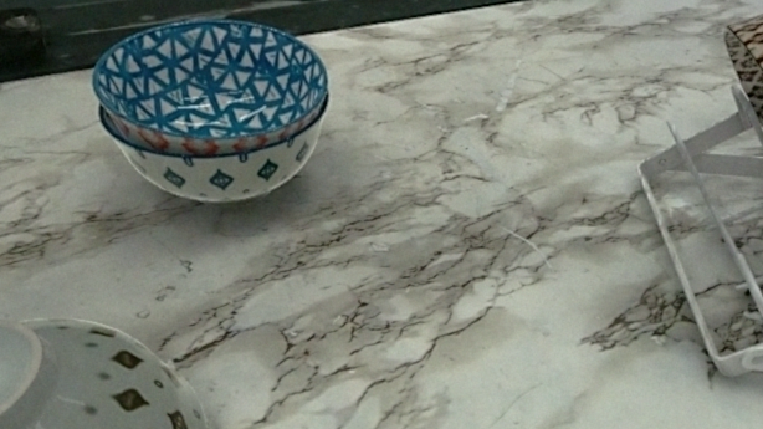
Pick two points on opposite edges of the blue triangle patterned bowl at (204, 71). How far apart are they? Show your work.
Real size ≈ 11.6 cm
Edges: (93, 87), (328, 87)
Apparent size = 328 − 93 = 235 px
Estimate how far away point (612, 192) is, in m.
0.383
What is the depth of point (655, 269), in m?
0.333
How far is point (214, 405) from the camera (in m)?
0.259
